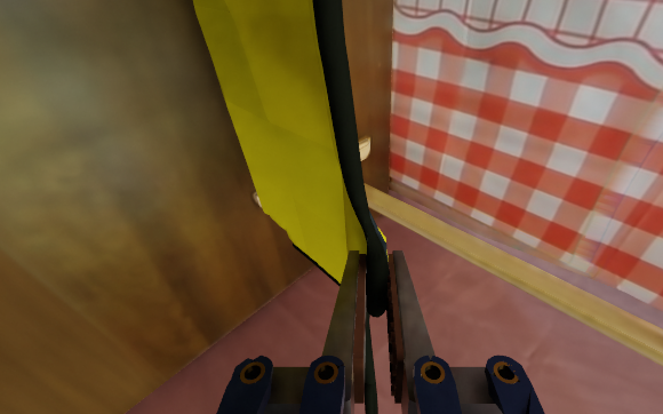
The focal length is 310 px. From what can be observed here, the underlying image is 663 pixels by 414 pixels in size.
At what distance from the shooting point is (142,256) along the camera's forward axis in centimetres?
36.0

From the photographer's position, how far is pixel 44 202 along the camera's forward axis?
0.29 meters

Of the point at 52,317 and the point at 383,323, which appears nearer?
the point at 52,317

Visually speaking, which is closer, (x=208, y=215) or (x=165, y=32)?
(x=165, y=32)

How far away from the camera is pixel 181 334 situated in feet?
1.44

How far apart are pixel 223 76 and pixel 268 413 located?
24.3 centimetres

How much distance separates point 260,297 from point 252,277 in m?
0.05

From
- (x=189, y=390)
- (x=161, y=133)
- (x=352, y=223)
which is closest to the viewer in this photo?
(x=352, y=223)

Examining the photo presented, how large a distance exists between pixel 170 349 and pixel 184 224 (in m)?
0.18

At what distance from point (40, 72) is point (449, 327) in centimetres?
53.2

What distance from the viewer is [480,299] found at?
0.49 metres

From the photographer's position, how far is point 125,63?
28.2 centimetres

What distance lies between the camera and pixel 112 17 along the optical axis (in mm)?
266

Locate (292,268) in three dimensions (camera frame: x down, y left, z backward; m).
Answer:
(0.105, 0.060, -0.540)

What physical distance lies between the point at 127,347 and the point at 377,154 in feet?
1.50

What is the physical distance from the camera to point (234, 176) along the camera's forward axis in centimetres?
39.4

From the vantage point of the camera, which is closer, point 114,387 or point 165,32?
point 165,32

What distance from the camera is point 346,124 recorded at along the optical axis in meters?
0.10

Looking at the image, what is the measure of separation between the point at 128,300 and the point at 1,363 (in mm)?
97

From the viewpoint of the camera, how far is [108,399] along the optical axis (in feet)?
1.33

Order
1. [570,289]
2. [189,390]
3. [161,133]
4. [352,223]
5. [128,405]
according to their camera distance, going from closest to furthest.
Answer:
[352,223] → [570,289] → [161,133] → [128,405] → [189,390]

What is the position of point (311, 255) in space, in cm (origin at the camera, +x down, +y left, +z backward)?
(4.8, 1.6, -30.5)

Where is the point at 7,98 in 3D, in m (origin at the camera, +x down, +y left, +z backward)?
(-0.075, 0.221, -0.250)
